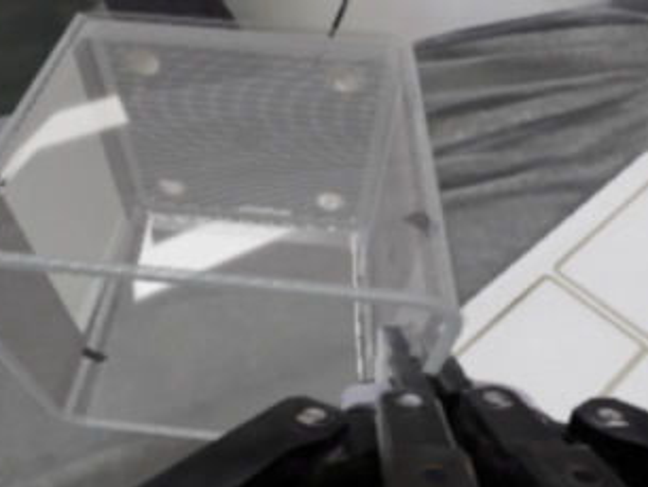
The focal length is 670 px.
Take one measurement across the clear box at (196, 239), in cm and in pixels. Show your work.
Actual span ≈ 11.8 cm
Endpoints: (181, 435), (214, 15)
Apparent span = √((214 - 181)² + (435 - 15)²) = 421 px
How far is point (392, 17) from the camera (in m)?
0.894
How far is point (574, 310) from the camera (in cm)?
29.0
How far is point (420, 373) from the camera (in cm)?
13.9
